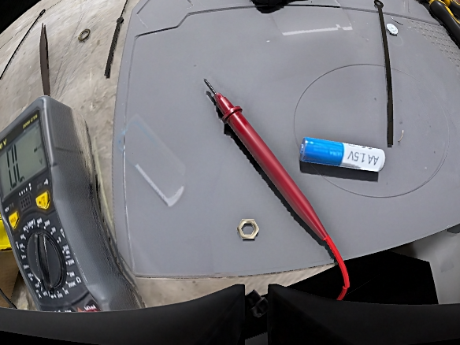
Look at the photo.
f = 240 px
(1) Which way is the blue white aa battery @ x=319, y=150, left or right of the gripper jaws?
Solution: right
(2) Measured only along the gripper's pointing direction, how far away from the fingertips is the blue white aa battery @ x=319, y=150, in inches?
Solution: 2.3 in
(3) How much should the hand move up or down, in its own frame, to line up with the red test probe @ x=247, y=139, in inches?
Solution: 2.2 in up
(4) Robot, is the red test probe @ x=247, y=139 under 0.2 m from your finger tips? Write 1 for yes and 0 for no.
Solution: 1
